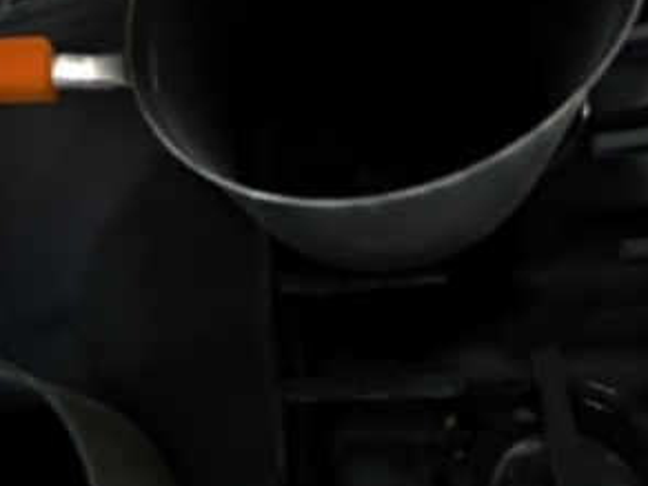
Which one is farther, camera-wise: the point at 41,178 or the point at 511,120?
point at 41,178
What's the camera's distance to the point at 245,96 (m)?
0.357
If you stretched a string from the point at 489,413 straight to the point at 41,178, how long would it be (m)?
0.314
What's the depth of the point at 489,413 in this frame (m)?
0.339
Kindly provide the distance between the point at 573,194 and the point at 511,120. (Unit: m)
0.069
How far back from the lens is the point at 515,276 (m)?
0.368
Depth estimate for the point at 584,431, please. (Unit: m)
0.329
